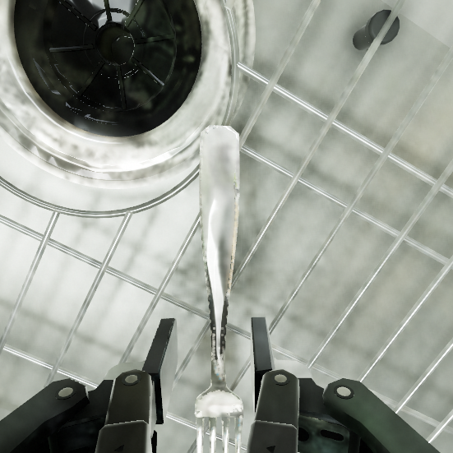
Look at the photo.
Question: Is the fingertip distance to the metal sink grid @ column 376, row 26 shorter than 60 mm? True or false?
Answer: false

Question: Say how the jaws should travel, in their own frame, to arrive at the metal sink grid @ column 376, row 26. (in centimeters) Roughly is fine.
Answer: right: 6; up: 12; forward: 1

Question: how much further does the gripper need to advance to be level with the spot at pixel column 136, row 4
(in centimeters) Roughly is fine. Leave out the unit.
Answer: 5

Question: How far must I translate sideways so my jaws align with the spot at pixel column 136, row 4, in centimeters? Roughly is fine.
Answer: left: 4

